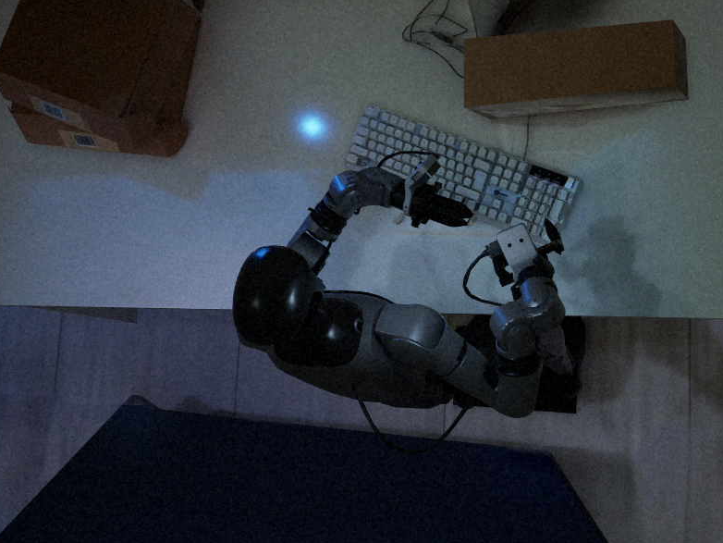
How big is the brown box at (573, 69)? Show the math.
Actual span ≈ 37.2 cm
Opposite edges: (464, 80), (686, 59)
Span in pixels = √((686 - 464)² + (80 - 59)²) = 223 px
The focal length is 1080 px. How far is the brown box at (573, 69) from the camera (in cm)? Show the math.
Depth = focal length × actual span / span in pixels = 1080 × 37.2 / 223 = 180.2 cm
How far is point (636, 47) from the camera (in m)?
1.746
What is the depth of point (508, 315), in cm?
158.2
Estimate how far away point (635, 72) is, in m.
1.739
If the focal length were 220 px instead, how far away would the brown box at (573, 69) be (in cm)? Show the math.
Depth = focal length × actual span / span in pixels = 220 × 37.2 / 223 = 36.7 cm
